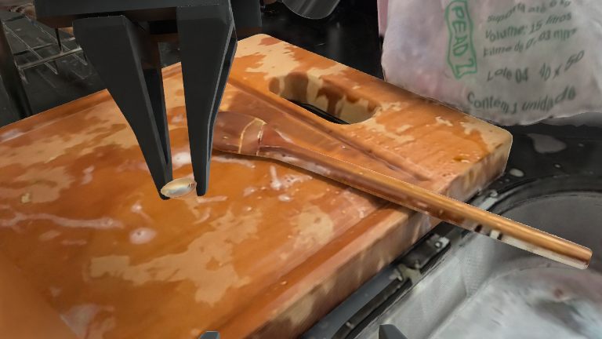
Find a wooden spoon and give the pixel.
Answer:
(238, 133)

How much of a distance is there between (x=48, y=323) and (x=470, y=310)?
30.5 centimetres

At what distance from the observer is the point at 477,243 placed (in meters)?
0.362

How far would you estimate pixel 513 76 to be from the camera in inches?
15.02

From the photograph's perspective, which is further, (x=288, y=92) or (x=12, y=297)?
(x=288, y=92)

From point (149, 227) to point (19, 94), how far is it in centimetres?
23.9

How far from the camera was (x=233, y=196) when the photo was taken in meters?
0.321

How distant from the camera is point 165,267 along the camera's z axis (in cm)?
27.6

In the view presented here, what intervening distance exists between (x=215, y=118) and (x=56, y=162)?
7.15 inches

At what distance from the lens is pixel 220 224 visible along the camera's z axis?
301 millimetres

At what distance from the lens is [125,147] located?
371 millimetres

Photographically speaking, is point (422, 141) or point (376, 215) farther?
point (422, 141)

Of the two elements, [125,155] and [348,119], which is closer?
[125,155]

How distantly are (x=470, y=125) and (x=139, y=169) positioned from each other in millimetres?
241

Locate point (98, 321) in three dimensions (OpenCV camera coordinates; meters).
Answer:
(-0.100, 0.075, 0.250)

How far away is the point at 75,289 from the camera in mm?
267

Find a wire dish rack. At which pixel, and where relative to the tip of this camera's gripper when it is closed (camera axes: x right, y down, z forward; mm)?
(9,75), offset (-249, -118, 327)

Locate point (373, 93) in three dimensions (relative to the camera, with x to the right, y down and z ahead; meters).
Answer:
(0.060, -0.063, 0.422)

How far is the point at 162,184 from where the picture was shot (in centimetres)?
21.6
